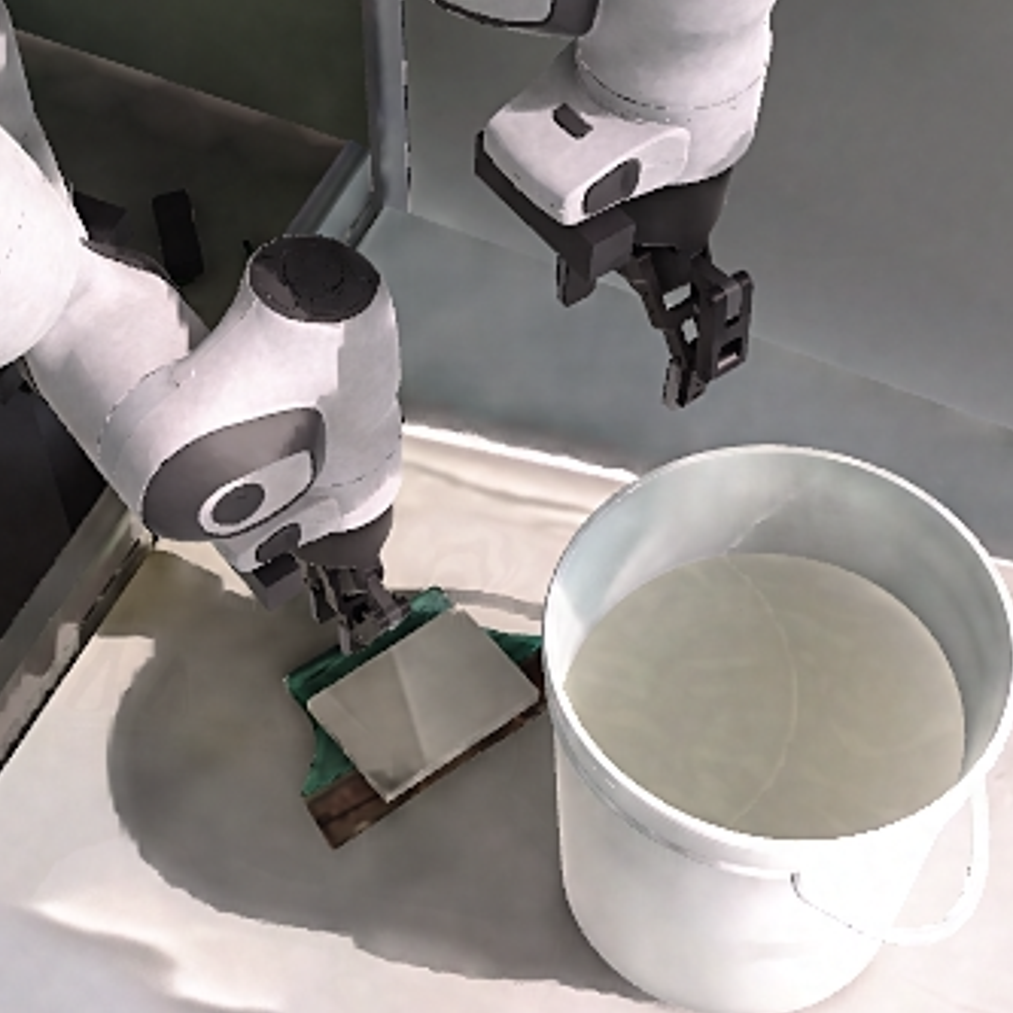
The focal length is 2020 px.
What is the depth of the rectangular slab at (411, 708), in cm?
140.0
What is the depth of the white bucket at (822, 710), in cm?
119.6
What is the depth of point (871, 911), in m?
1.130
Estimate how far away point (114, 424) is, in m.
1.079
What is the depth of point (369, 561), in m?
1.243
